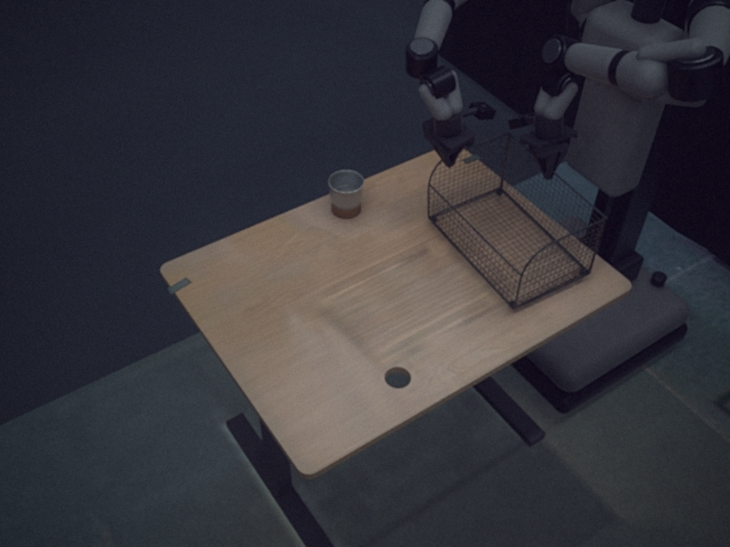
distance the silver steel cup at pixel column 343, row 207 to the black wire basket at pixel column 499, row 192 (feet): 1.2
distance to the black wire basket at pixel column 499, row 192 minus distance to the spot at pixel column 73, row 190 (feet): -3.0
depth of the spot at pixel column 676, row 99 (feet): 4.5
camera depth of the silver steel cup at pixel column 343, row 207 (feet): 5.8
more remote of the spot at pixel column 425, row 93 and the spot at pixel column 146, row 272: spot at pixel column 146, row 272
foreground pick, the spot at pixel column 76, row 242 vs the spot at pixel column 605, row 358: spot at pixel column 605, row 358
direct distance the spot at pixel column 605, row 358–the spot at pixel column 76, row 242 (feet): 5.4
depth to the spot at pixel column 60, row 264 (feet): 8.2
